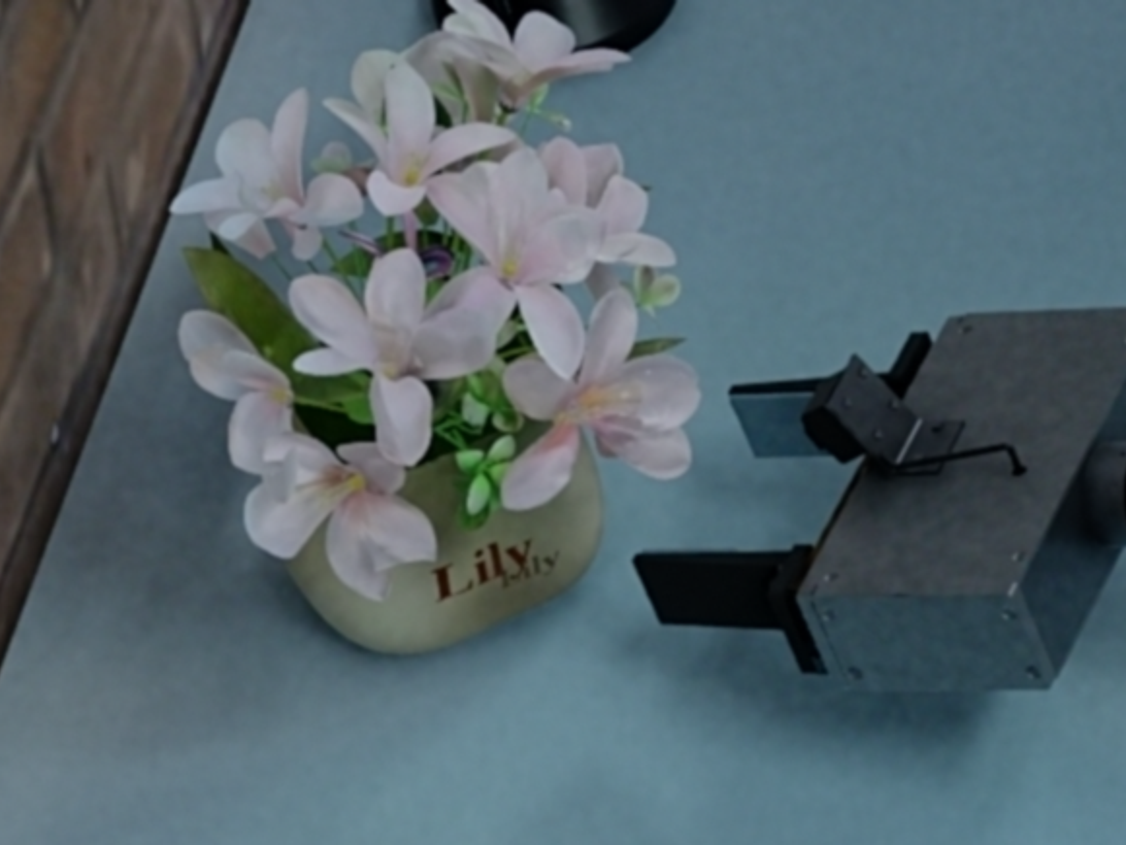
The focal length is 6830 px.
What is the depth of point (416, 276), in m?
2.31
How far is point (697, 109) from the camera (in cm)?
264.7
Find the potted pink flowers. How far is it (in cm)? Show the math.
Position in the image: (445, 523)
Endpoints: (355, 64), (549, 600)
Span in pixels = sqrt((549 - 355)**2 + (600 - 64)**2) = 570 px
Actual span ~ 20.4 cm
Depth = focal length * actual span / span in pixels = 6830 * 20.4 / 570 = 244.4 cm
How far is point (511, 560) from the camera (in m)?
2.43
